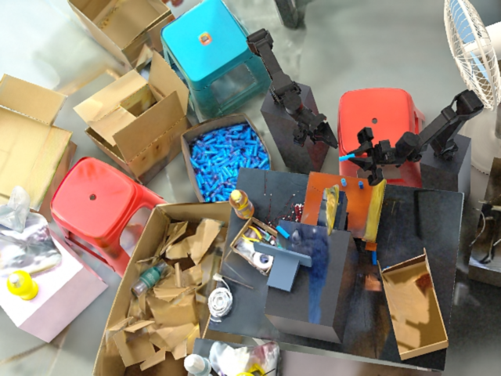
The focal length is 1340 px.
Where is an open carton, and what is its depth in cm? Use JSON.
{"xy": [121, 118], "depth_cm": 539.6}
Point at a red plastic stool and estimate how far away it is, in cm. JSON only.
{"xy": [73, 202], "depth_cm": 510.4}
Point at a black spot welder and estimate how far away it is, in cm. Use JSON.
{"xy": [320, 300], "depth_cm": 419.8}
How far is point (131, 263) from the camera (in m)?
5.021
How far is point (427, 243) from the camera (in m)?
4.569
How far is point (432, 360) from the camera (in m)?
4.463
